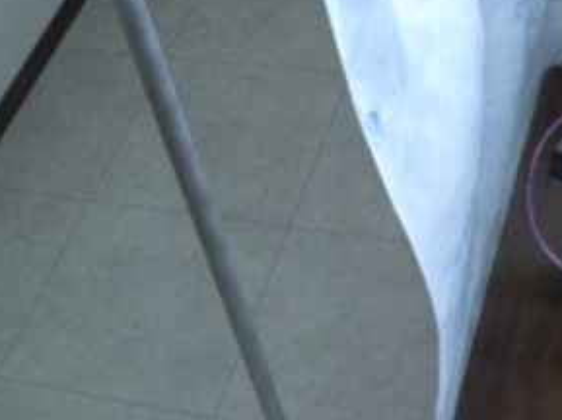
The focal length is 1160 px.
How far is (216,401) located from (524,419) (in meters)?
1.145

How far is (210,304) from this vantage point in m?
2.947

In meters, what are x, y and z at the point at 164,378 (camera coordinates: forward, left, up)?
(2.821, 0.286, -0.412)

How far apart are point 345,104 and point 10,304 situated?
3.590 feet

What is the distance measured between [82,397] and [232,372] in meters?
0.376

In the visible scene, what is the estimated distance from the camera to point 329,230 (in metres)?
3.040

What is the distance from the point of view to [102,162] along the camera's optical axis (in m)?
3.367

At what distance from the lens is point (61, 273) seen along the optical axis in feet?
10.204

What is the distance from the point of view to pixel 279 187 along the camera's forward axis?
3.174m

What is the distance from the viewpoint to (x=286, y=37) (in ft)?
11.762

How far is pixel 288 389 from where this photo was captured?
107.60 inches

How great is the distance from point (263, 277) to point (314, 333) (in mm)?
233

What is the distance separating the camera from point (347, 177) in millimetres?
3152

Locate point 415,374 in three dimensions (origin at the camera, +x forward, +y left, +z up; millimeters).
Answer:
(2698, -316, -386)

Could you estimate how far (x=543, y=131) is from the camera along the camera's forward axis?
2.123m

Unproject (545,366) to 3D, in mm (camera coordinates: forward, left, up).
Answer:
(1793, -414, -245)
